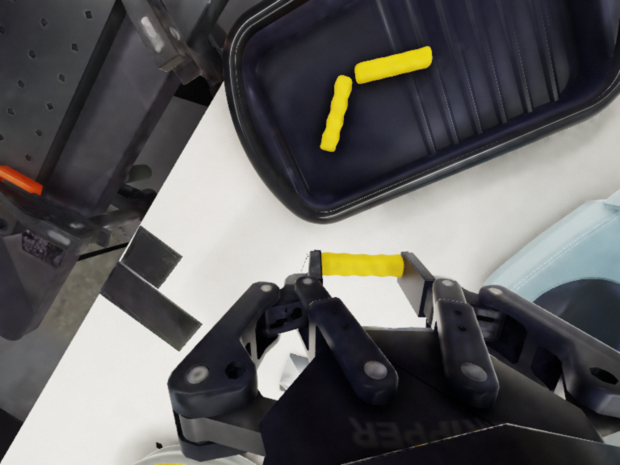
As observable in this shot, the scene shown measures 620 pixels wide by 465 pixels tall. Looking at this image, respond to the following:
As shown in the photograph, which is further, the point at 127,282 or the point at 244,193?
the point at 127,282

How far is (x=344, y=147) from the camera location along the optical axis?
22.0 centimetres

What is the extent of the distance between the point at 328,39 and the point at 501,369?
0.221m

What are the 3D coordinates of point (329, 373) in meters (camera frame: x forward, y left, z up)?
(0.080, -0.006, -0.041)

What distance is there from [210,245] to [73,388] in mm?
282

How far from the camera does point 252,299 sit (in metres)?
0.110

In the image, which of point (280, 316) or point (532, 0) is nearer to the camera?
point (280, 316)

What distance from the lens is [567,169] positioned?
0.688 ft

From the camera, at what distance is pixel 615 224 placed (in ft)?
0.582

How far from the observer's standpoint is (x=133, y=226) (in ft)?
3.610

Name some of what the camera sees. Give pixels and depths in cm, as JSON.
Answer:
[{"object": "yellow stick", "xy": [338, 266], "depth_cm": 16.1}]

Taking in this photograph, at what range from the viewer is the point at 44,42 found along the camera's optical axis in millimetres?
202

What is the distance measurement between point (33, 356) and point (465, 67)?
2055 millimetres

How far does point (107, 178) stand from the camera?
0.794 feet

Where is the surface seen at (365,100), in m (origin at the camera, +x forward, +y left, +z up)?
(0.208, -0.042, 0.101)

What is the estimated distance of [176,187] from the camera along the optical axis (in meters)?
0.249

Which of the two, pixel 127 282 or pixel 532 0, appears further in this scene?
pixel 127 282

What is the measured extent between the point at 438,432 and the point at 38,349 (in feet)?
6.471
